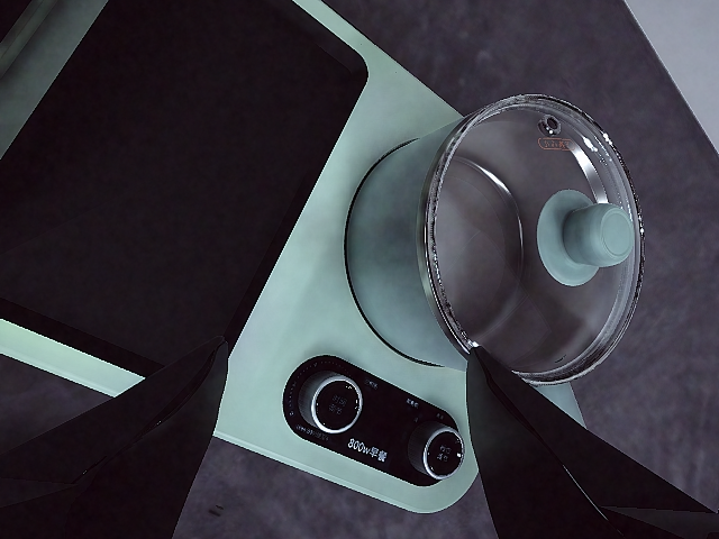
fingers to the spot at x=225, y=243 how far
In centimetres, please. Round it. 20
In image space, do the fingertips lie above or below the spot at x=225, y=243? below
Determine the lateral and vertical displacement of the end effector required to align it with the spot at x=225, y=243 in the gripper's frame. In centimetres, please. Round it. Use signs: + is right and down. (-8, +4)
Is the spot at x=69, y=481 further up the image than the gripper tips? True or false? false
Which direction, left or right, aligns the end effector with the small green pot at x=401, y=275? right
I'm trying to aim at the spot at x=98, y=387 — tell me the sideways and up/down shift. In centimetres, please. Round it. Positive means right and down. (-13, +9)
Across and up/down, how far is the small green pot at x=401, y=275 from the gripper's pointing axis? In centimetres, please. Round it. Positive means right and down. (+2, +5)
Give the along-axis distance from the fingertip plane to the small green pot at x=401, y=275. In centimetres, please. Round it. 15
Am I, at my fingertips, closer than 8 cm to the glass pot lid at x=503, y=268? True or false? false
